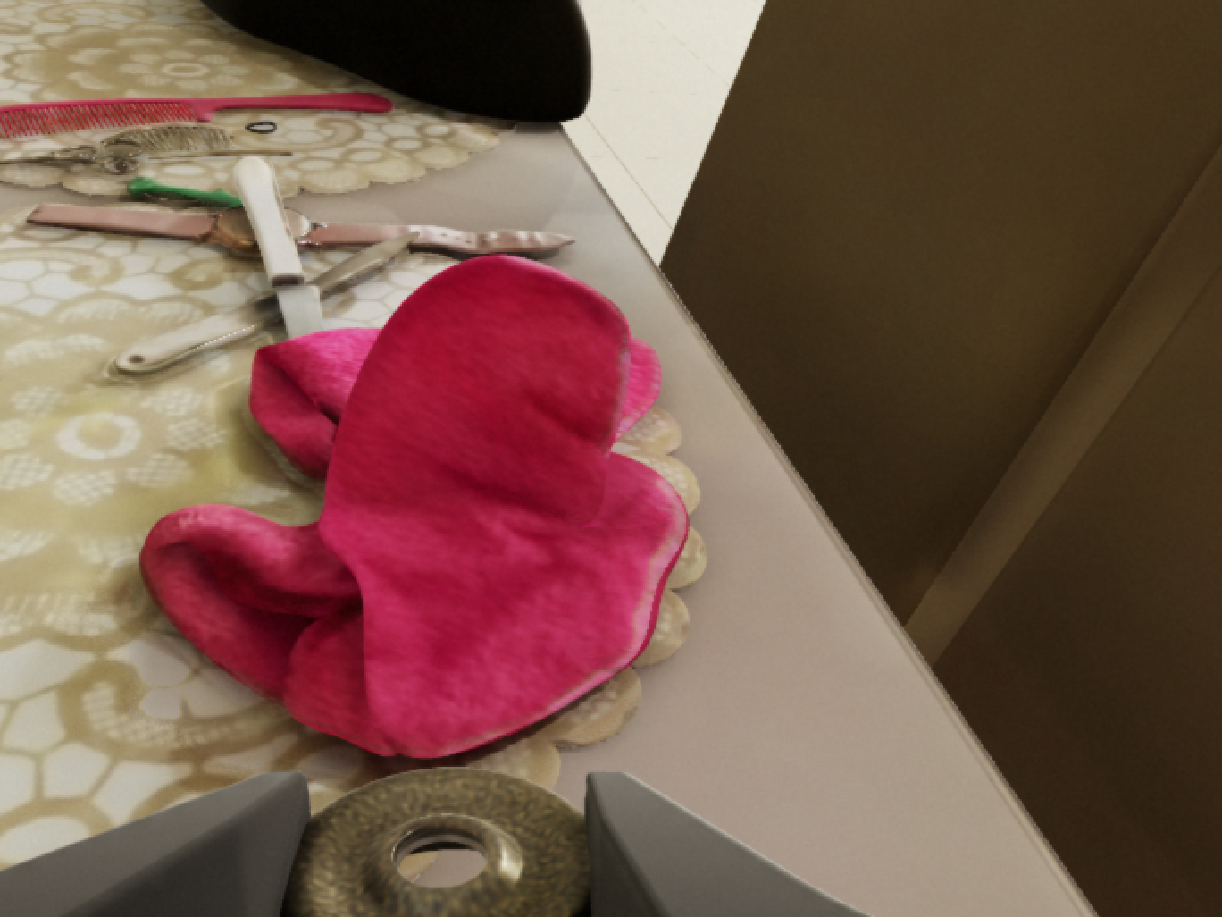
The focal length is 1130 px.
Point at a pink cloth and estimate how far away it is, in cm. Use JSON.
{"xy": [527, 510], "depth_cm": 28.1}
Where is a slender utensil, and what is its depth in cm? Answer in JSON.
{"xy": [172, 340], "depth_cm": 38.5}
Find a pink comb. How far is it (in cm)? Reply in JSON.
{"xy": [340, 100], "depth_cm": 60.9}
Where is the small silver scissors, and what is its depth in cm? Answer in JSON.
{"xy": [63, 152], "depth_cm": 51.1}
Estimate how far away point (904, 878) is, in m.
0.249
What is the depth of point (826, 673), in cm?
29.9
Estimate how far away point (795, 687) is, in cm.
29.4
